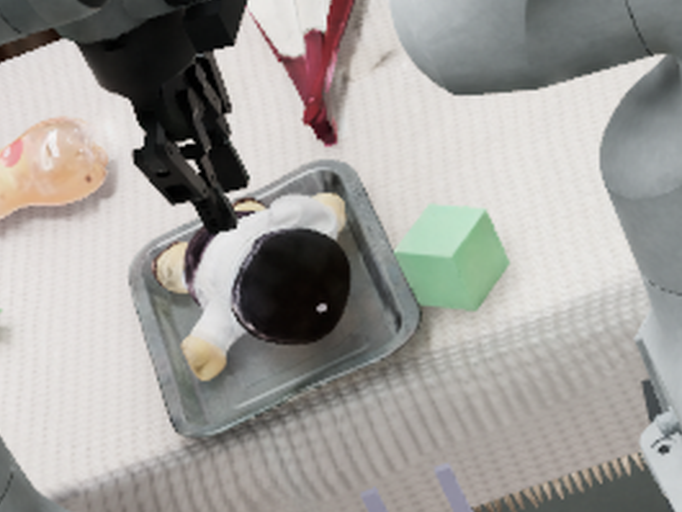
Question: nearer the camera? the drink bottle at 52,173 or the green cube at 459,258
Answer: the green cube

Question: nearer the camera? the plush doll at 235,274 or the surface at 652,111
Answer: the surface at 652,111

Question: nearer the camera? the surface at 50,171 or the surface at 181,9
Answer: the surface at 181,9

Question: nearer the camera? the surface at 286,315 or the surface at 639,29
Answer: the surface at 639,29

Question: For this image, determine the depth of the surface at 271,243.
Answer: 182 centimetres

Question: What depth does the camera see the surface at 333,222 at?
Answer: 185 centimetres

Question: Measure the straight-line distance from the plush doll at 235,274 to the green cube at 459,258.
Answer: 16 centimetres

